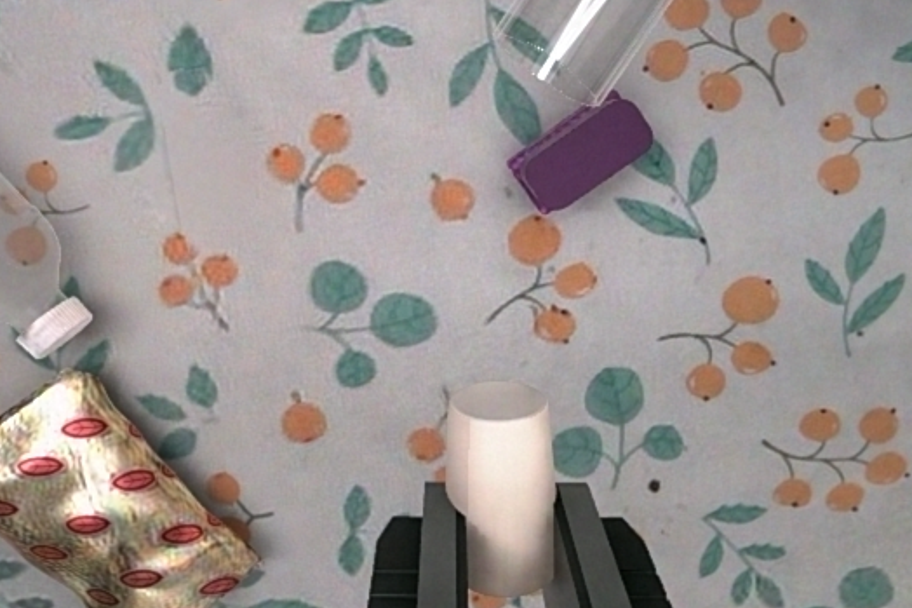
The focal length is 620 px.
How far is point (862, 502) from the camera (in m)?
0.355
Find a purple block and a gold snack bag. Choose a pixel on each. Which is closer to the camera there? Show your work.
Purple block: pixel (585, 141), depth ≈ 28.5 cm
Gold snack bag: pixel (167, 554), depth ≈ 32.5 cm
Depths: 28.5 < 32.5
Answer: purple block
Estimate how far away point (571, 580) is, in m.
0.084
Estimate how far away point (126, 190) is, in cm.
33.1
